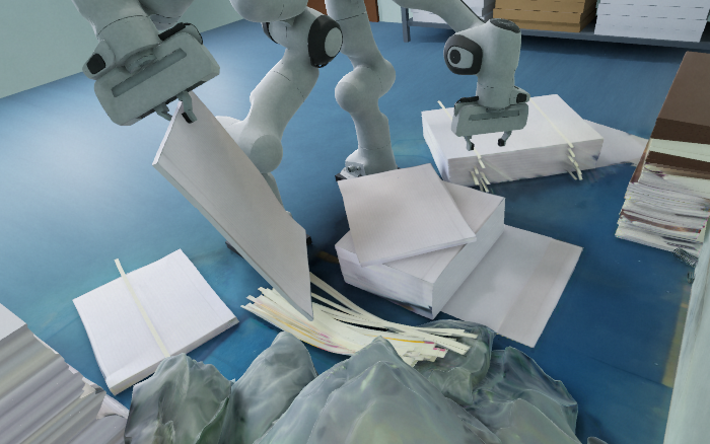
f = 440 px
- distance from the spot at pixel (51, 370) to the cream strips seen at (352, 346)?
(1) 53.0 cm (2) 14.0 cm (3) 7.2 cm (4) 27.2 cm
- 1
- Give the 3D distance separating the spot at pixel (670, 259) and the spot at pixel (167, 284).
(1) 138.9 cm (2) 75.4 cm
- 1
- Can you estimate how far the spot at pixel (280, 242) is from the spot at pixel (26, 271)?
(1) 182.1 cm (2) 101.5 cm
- 2
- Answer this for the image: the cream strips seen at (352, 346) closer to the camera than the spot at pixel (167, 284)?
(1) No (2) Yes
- 2
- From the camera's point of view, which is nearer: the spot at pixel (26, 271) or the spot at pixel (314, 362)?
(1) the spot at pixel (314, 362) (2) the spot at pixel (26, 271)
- 1
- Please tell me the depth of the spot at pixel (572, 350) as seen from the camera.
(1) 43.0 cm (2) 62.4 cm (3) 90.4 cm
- 3
